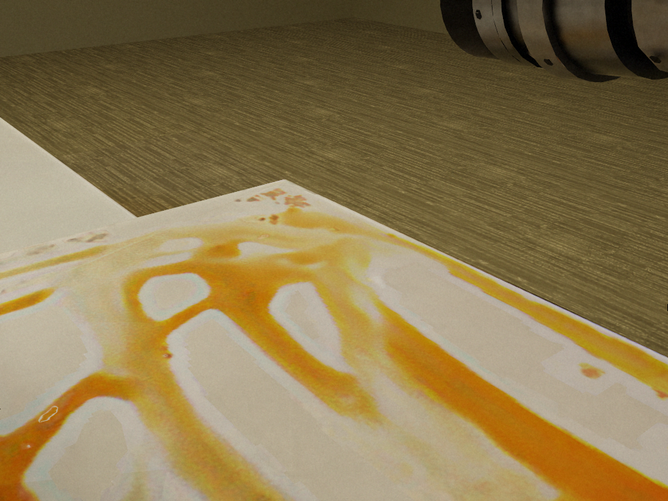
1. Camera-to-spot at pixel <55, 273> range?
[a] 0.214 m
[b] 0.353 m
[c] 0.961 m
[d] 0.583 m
b
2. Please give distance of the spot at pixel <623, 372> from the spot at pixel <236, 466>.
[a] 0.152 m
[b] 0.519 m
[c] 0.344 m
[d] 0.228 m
a
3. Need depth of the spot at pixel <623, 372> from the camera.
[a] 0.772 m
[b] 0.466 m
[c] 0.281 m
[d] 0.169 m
c
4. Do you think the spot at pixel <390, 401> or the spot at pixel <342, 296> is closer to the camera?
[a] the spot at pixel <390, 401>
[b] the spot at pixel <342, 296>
a
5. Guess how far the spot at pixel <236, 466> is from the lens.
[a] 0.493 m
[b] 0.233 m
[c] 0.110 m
b
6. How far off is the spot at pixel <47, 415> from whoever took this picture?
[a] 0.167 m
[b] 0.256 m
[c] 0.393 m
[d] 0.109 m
b
